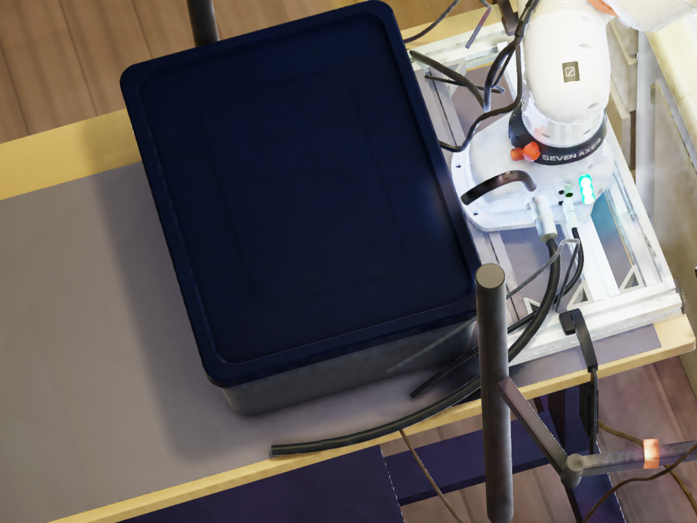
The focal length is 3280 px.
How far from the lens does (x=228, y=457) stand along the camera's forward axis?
4401mm

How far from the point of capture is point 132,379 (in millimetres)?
4466

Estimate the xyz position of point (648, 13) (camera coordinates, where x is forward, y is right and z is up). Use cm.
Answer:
(413.0, 37.8, 31.2)

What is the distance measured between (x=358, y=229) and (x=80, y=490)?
0.510 meters

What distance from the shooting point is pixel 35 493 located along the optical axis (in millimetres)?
4393

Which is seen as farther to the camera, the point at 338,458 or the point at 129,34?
the point at 129,34

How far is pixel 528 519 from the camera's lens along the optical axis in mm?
5344

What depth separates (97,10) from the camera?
5880mm

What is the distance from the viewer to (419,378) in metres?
4.442

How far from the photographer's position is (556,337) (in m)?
4.420

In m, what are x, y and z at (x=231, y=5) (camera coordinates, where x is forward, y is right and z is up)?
(5.865, -0.209, 0.457)

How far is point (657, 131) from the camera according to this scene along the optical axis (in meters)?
4.945

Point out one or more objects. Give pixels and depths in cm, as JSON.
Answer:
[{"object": "grey cord", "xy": [569, 240], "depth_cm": 424.8}]

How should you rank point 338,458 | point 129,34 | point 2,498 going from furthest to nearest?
point 129,34
point 338,458
point 2,498

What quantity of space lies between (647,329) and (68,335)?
792mm

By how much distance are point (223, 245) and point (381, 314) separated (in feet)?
0.774

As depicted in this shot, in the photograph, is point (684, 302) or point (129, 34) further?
point (129, 34)

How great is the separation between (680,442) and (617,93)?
1270 millimetres
